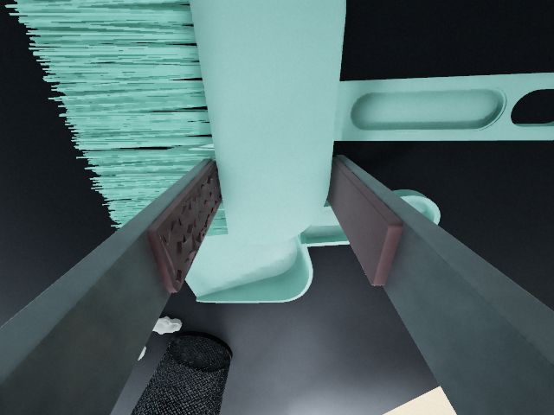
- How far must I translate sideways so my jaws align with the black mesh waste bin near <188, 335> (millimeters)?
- Left: 105 millimeters.
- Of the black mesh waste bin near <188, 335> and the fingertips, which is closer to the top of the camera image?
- The fingertips.
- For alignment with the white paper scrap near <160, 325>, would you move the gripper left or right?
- Left.
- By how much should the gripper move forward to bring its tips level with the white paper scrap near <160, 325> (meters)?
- 0.060 meters.
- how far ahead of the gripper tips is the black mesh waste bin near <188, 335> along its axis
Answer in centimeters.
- 6.0 centimeters.
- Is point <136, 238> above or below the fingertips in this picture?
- Below.
